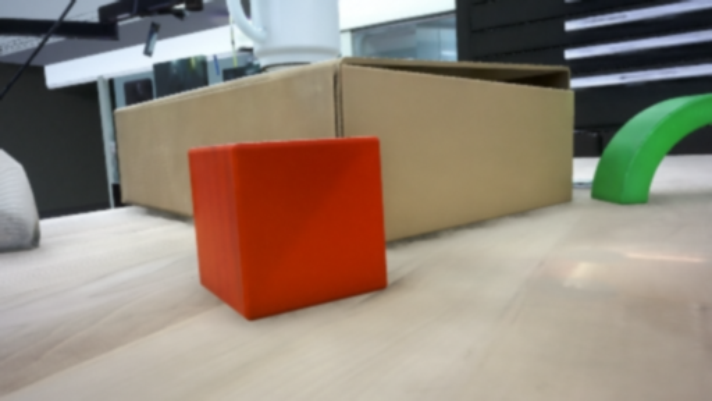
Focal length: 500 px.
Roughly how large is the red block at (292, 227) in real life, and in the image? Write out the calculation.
Physical size: about 6.7 cm
Edges: (196, 236), (383, 220)
Apparent size = sqrt((383 - 196)^2 + (236 - 220)^2) = 188 px
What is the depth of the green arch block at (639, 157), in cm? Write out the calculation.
Physical size: about 8.8 cm
Edges: (604, 201), (690, 96)
Apparent size = sqrt((690 - 604)^2 + (201 - 96)^2) = 136 px
Distance = focal length * physical size / apparent size = 500 * 8.8 / 136 = 32.4 cm
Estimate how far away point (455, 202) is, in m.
0.270
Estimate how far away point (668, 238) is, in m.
0.227
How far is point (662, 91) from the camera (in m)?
0.858
